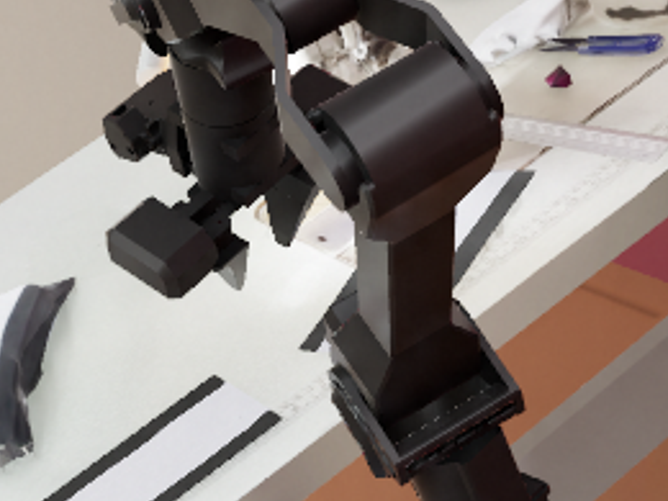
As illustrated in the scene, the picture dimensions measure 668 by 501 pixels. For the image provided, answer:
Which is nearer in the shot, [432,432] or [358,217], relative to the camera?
[358,217]

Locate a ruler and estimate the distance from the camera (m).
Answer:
[517, 129], 1.462 m

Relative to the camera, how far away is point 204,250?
111.0cm

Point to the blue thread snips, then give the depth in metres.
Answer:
(641, 39), 1.502 metres

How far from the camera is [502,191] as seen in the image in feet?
4.59

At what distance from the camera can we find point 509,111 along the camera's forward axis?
149.5 centimetres

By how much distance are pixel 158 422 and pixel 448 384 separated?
0.32 m

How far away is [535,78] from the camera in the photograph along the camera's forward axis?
1.52 metres

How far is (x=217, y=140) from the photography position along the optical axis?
1095 mm

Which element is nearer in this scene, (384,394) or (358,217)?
(358,217)

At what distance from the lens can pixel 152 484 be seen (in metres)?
1.25

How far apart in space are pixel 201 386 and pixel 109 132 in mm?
252

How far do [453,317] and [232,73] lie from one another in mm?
181

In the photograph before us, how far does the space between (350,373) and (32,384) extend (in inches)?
17.03

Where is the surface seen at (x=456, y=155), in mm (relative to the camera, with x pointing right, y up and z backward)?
(52, 41, -809)

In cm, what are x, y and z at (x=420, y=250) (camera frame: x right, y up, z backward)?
(4.1, 0.0, -89.8)

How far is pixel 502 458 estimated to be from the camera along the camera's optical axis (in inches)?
41.66

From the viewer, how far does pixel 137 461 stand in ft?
4.20
